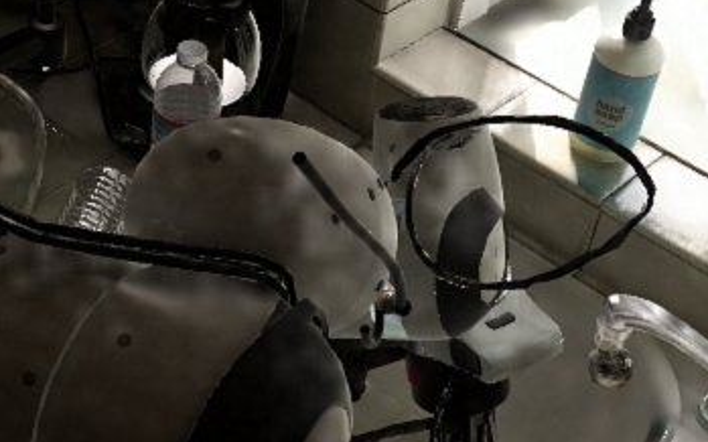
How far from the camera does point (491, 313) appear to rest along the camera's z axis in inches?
43.81

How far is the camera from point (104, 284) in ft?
2.147

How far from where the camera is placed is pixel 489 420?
3.967 ft

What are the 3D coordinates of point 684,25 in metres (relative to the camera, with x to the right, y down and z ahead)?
(0.357, -0.212, 1.776)

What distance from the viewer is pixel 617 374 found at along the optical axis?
1288 mm

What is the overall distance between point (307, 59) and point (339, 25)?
2.80 inches

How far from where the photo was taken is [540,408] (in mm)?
1630

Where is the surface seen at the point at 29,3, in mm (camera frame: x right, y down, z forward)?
(-371, -250, 1799)

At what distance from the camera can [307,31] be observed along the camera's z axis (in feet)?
5.526

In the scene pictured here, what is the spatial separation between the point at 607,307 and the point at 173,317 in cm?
67.8

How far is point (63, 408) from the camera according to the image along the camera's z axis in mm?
632

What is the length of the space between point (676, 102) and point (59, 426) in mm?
1140

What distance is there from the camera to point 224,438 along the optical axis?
0.615m

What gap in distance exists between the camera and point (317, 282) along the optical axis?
0.730m

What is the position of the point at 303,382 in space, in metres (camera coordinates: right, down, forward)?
(-0.020, 0.065, 0.634)
